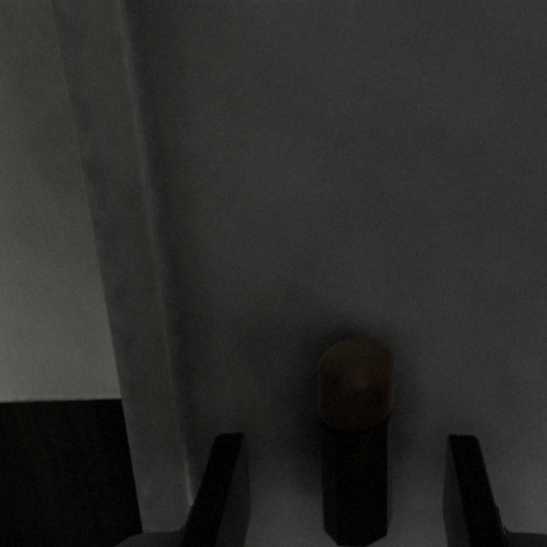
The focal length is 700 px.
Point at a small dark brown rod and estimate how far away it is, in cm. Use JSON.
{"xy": [359, 493], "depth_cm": 14.6}
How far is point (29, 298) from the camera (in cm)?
33.6
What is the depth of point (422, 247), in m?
0.14
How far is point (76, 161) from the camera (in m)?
0.31
